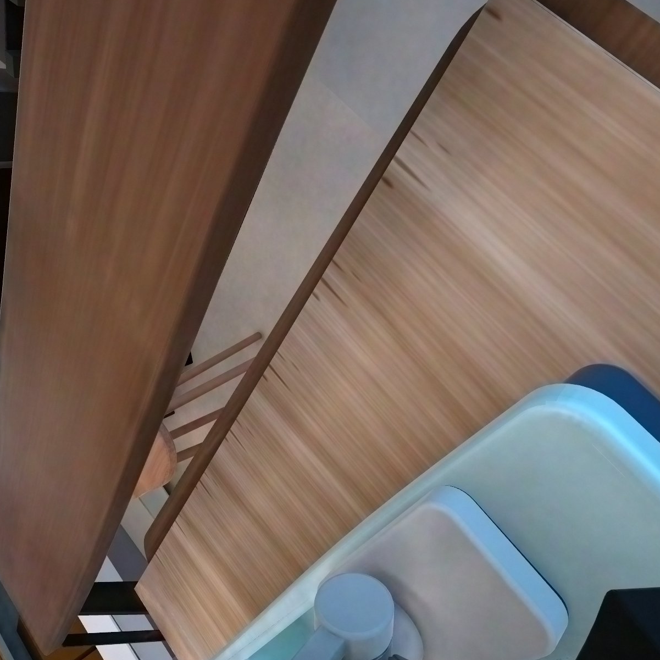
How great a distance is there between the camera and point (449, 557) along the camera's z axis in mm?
156

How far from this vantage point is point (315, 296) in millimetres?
289

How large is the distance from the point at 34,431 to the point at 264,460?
15.7 cm

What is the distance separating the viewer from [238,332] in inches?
57.75

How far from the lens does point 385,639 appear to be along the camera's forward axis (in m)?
0.152

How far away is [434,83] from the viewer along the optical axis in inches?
8.97

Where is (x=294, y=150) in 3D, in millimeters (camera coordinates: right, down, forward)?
(-77, -394, 1166)

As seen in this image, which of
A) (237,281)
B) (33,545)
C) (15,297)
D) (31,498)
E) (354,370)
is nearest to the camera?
(354,370)

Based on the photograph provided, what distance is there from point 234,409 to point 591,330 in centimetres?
25.5

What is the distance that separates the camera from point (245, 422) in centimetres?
36.1

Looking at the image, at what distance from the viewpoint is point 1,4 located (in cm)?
111.5

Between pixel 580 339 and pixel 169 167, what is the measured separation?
166 mm

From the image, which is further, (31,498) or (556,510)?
(31,498)

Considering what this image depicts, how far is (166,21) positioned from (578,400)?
166 mm

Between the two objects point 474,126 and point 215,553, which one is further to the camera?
point 215,553

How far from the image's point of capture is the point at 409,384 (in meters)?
0.265

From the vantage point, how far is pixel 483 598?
152 millimetres

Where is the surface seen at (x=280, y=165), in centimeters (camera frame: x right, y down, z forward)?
(-11.2, -37.3, 120.4)

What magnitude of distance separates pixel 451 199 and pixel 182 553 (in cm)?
40.3

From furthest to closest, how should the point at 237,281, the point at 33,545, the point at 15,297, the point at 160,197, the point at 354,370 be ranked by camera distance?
the point at 237,281, the point at 33,545, the point at 15,297, the point at 354,370, the point at 160,197

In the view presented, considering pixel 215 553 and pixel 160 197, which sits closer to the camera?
pixel 160 197

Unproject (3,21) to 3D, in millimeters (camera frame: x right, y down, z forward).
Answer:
(-700, -661, 1130)

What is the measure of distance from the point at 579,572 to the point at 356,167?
3.331 feet
